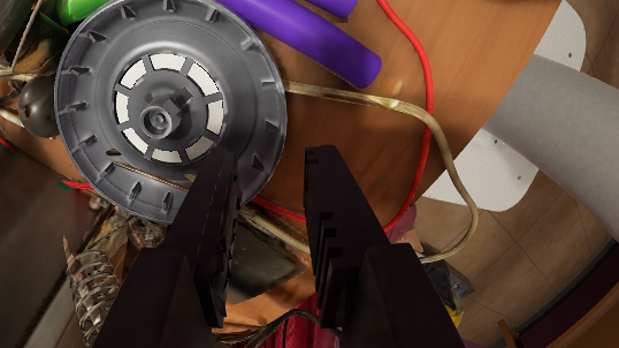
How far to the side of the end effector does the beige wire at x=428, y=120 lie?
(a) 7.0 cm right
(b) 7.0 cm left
a
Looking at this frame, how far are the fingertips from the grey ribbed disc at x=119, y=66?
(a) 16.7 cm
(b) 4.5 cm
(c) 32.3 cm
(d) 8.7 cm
d
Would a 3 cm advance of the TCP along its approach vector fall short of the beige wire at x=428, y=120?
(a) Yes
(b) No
a
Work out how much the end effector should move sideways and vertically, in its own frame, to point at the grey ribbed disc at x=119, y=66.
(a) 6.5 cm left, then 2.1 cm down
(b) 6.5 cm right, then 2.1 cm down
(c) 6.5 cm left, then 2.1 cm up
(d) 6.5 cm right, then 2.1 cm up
c
